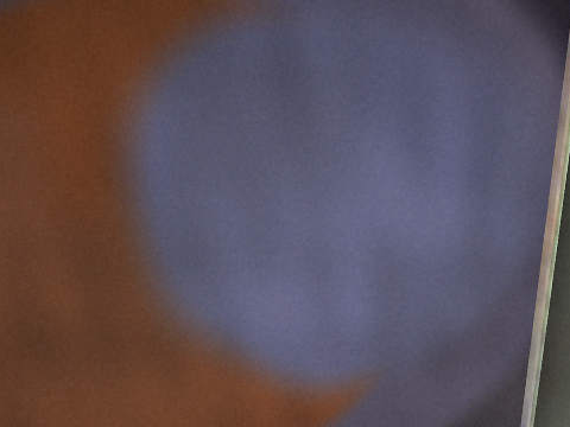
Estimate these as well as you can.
1. What depth would a depth sensor at the camera report for the spot at pixel column 569, row 5? I need it in meters. Leave out the unit.
0.093
2. Taking depth into account, what's the distance between the spot at pixel column 569, row 5 and the spot at pixel column 68, row 106? I need it in meters. Leave out the unit.
0.056
3. The spot at pixel column 89, row 244 is how far from the camera? I need it in meters. Leave out the unit.
0.097
4. In this picture, how far from the camera is the spot at pixel column 254, row 265? I need it in meters. Leave out the unit.
0.101
5. Need depth of the spot at pixel column 483, row 220 from the camera. I need it in meters. Leave out the unit.
0.103
